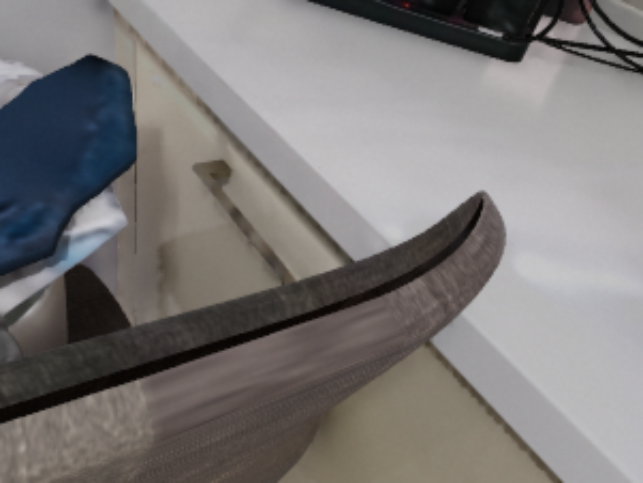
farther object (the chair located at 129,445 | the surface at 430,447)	the surface at 430,447
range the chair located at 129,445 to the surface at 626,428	24.9 centimeters
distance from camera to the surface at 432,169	48.6 centimeters
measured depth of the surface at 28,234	44.5 centimeters
